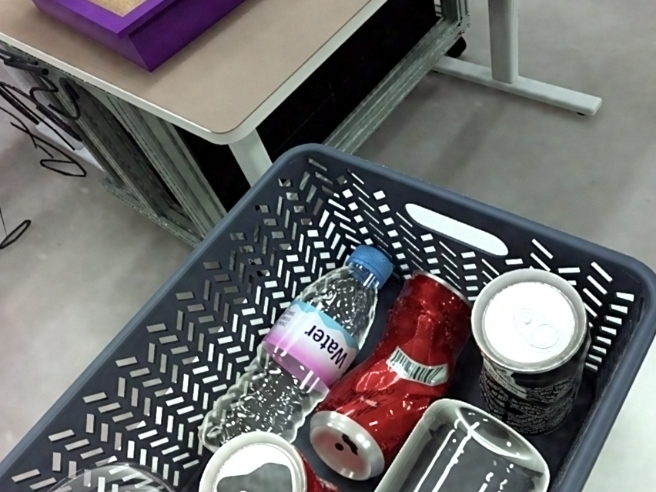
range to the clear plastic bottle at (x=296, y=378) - 0.357 m
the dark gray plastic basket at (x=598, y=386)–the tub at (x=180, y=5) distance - 0.588 m
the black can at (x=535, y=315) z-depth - 0.276 m
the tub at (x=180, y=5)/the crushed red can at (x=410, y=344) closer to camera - the crushed red can
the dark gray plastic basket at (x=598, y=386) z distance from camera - 0.343 m
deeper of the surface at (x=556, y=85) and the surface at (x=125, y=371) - the surface at (x=556, y=85)
